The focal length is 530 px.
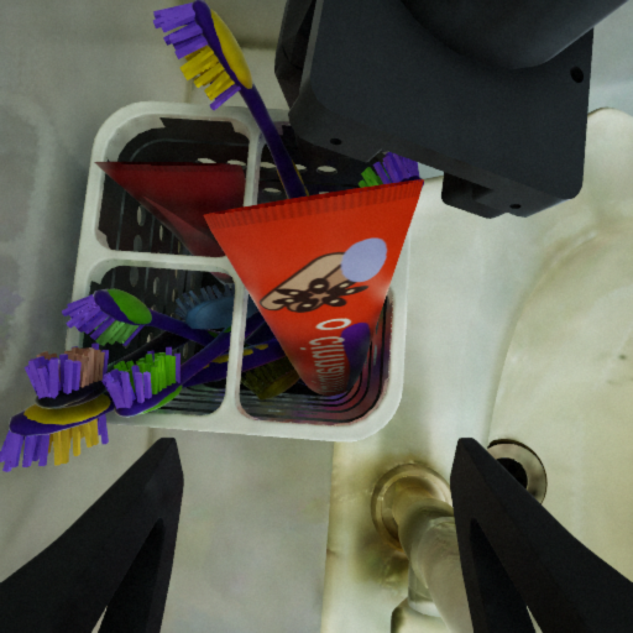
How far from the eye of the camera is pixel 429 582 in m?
0.20

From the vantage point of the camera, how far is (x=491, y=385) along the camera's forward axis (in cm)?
35.4

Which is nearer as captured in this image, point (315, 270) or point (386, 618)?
point (315, 270)

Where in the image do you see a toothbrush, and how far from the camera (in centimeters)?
(234, 74), 15.8 centimeters

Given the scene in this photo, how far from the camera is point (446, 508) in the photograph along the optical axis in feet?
0.84

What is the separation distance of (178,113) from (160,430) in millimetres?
186

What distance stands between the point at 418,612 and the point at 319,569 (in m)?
0.07

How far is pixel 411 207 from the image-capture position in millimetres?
126

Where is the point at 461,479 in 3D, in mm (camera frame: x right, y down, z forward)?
(28, 32, 103)

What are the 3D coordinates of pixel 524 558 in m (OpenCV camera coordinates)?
(0.029, 0.034, 0.074)

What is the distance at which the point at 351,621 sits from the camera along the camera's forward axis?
0.32m

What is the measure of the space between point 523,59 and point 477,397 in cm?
26.8

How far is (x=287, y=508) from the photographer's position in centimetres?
30.1

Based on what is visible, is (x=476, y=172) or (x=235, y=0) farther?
(x=235, y=0)

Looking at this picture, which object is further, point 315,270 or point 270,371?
point 270,371

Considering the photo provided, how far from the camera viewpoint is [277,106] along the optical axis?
332 mm

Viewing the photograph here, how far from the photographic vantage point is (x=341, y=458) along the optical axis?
33.3 cm

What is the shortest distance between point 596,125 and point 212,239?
0.958 feet
